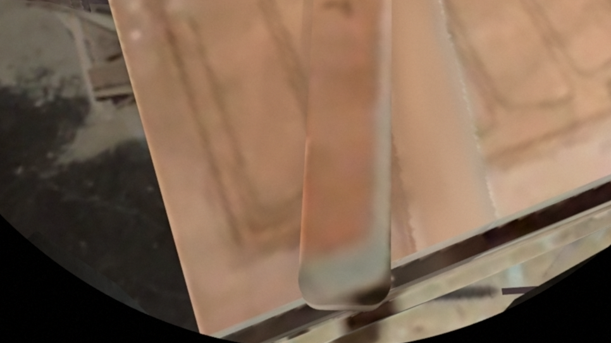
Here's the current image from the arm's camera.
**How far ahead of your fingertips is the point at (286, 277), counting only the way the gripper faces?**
4.6 centimetres

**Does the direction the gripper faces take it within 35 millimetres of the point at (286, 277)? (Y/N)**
Y

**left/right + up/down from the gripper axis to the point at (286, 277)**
left 0.8 centimetres and down 1.8 centimetres

